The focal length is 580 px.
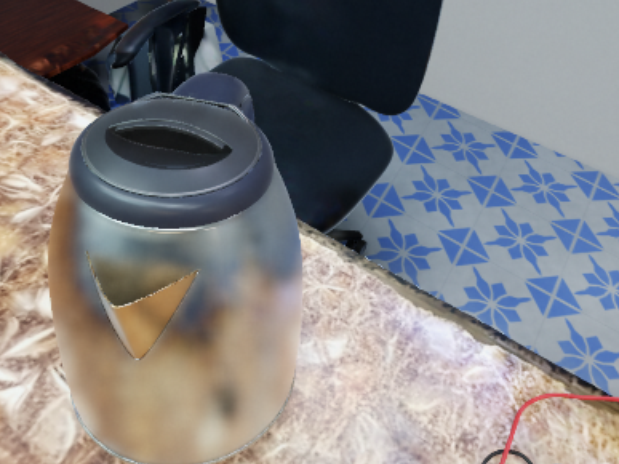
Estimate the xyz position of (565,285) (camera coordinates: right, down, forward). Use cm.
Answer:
(78.8, 16.5, 176.5)

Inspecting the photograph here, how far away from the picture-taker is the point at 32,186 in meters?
0.541

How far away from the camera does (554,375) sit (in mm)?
444

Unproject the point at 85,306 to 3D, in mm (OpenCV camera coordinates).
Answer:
(-108, 36, 288)

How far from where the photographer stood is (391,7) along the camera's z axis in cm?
117.3

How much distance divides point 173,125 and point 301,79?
1212mm

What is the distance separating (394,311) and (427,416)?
90mm

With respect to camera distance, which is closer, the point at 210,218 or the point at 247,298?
the point at 210,218

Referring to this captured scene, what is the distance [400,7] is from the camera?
3.806ft

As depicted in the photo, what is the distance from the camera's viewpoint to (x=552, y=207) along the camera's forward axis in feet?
6.531

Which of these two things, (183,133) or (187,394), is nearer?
(183,133)

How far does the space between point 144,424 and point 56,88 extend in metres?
0.443

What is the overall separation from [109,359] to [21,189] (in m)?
0.304

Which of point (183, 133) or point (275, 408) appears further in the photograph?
point (275, 408)

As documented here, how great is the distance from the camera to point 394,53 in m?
1.238

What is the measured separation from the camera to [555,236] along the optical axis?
1901mm

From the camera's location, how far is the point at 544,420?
16.51 inches

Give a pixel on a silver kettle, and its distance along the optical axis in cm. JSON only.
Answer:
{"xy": [127, 266], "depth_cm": 27.0}
